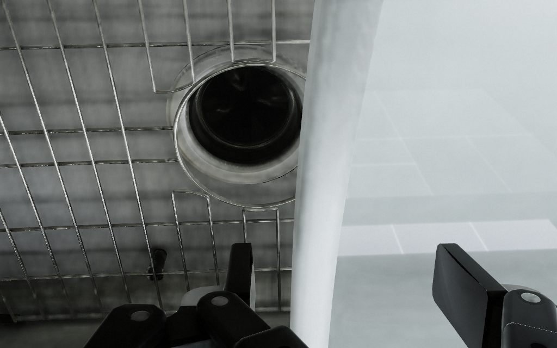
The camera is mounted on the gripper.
Query: Who is nearer to the camera, the sink bottom grid at pixel column 160, row 254 or the surface at column 186, row 171?
Result: I'd say the surface at column 186, row 171.
Query: Depth comparison between the surface at column 22, row 334 and the surface at column 93, row 125: which is farther?
Result: The surface at column 22, row 334, it's more distant.
Query: Give me the depth of the surface at column 112, row 291. A rough figure will do.
Result: 44 cm, roughly.
Query: the surface at column 319, row 107 or the surface at column 239, row 6 nearer to camera
Result: the surface at column 319, row 107
